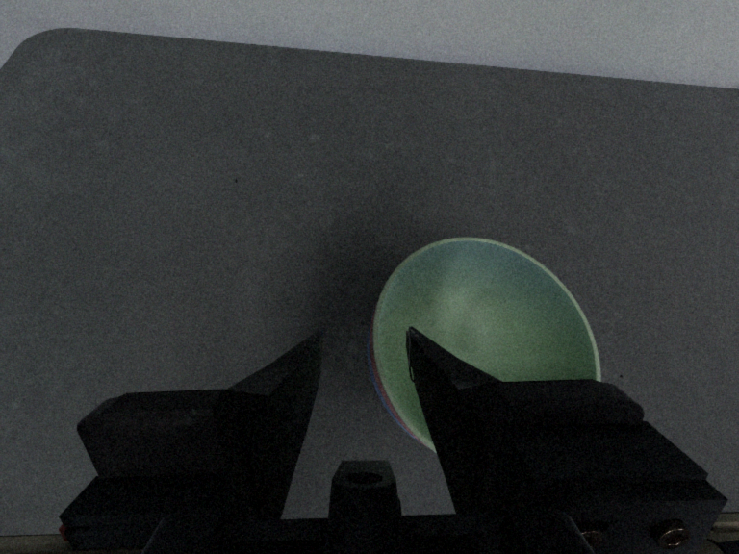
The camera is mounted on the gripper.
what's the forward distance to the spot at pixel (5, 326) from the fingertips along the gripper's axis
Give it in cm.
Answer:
11.2 centimetres
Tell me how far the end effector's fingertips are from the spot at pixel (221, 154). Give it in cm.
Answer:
34.3 centimetres
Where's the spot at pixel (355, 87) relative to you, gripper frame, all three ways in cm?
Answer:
left 1.4 centimetres, then up 21.7 centimetres, then forward 38.0 centimetres
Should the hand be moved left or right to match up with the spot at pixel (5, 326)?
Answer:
left
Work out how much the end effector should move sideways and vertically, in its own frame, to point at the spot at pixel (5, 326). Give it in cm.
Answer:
left 33.3 centimetres, then down 5.2 centimetres
